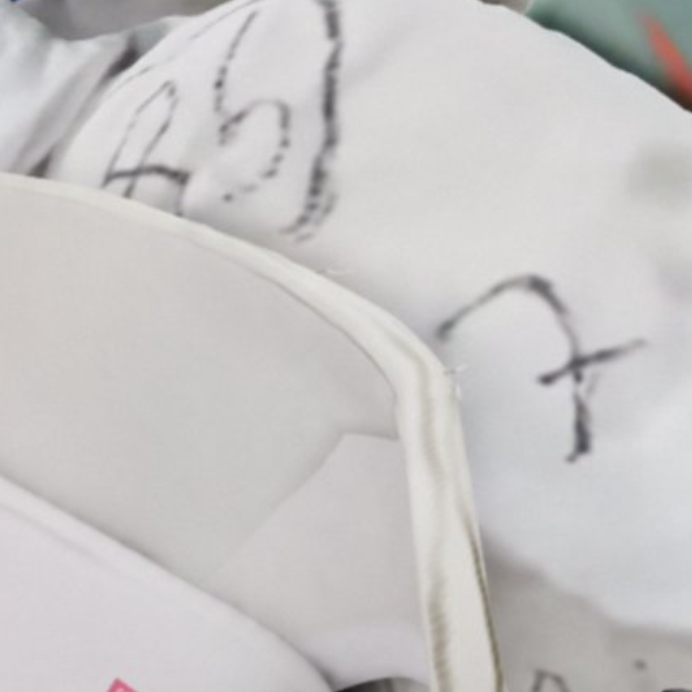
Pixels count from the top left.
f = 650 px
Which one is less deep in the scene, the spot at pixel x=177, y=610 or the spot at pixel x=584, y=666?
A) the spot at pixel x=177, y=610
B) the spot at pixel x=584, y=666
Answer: B)
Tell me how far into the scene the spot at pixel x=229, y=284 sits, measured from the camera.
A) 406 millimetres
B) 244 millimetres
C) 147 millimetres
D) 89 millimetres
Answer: C)
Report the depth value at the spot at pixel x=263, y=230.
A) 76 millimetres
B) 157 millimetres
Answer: B)
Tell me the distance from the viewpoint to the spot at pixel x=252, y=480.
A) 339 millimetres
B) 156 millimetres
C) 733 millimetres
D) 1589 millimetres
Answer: B)
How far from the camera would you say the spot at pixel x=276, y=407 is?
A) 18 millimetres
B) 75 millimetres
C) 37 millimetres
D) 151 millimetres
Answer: D)
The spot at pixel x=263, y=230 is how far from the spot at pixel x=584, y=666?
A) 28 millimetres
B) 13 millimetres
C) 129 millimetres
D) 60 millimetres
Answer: C)
